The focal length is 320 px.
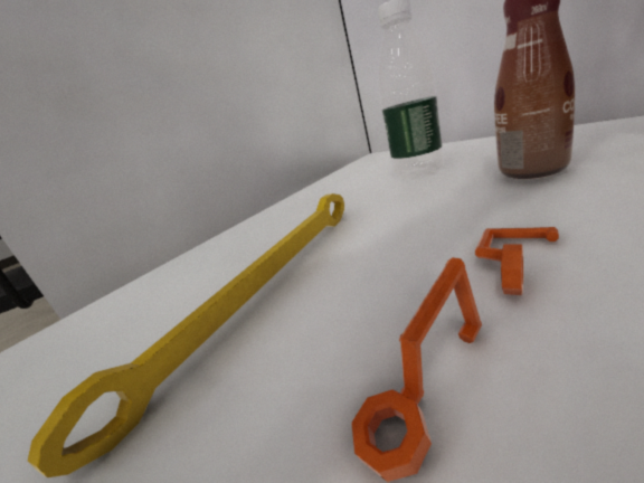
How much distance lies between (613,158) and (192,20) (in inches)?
17.15

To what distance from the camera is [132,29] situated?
31.9 centimetres

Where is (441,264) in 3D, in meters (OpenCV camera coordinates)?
(0.072, 0.014, 0.191)

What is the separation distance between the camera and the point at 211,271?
0.281m

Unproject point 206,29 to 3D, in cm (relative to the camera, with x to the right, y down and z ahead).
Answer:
(-12.7, -23.5, 36.9)

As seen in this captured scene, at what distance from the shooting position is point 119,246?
32.5 cm

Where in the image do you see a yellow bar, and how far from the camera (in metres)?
[196, 327], 0.169 metres

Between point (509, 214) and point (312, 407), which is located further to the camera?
point (509, 214)

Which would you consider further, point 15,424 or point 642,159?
point 642,159

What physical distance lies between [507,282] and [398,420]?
0.254 feet

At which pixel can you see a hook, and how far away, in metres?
(389, 471), 0.089 metres

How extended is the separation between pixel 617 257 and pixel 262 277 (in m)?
0.195

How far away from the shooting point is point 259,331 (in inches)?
7.11

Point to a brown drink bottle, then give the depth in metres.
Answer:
(537, 113), 0.245 metres

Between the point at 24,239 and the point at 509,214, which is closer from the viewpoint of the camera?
the point at 509,214

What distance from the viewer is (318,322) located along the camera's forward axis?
173 mm

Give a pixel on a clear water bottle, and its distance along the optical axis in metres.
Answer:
[415,128], 0.337 metres

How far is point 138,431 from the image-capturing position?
14.0 centimetres

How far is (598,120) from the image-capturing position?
1.272 ft

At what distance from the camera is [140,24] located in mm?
324

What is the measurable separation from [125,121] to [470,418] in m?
0.363
